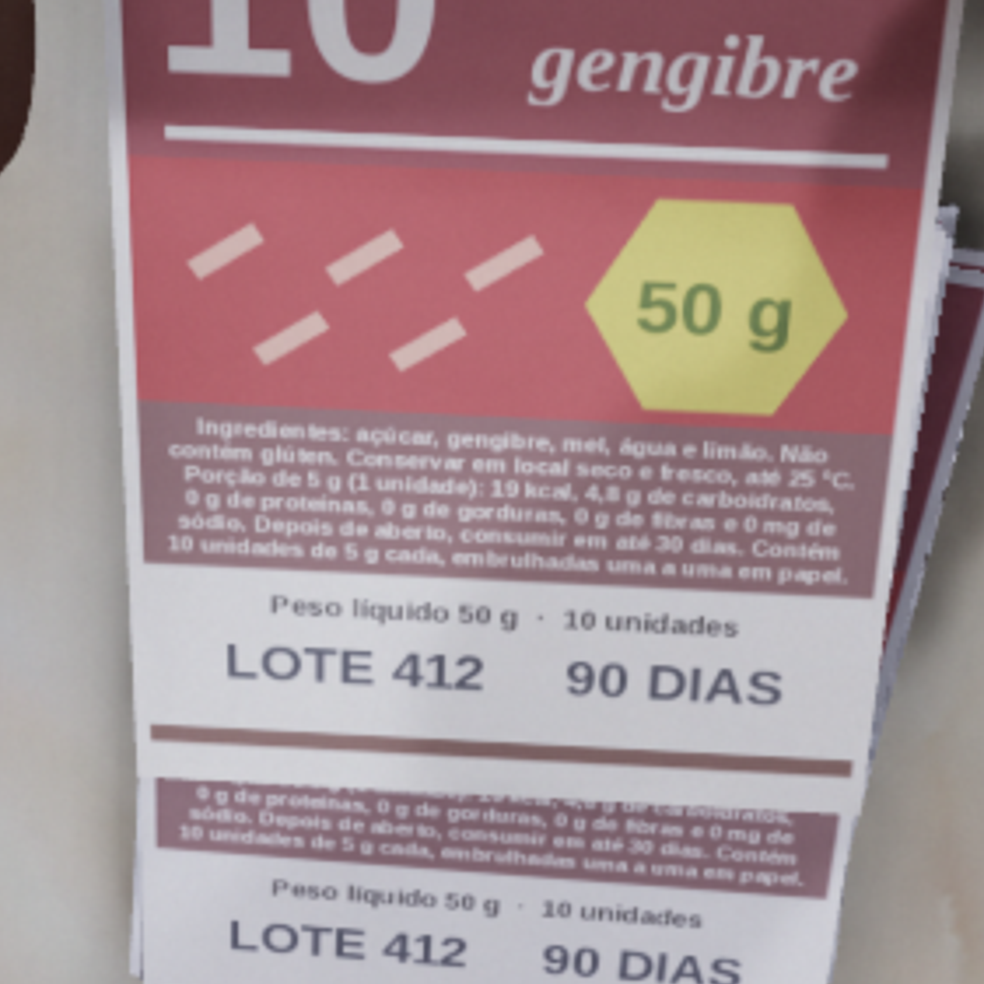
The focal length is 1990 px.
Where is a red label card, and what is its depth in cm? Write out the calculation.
Position in the image: (369, 47)
Edge pixels: (115, 281), (924, 310)
Apparent size = √((924 - 115)² + (310 - 281)²) = 810 px
Actual size ≈ 6.7 cm
Distance = focal length × actual size / apparent size = 1990 × 6.7 / 810 = 16.5 cm
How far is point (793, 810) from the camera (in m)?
0.184
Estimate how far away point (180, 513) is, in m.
0.175
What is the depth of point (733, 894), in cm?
19.0
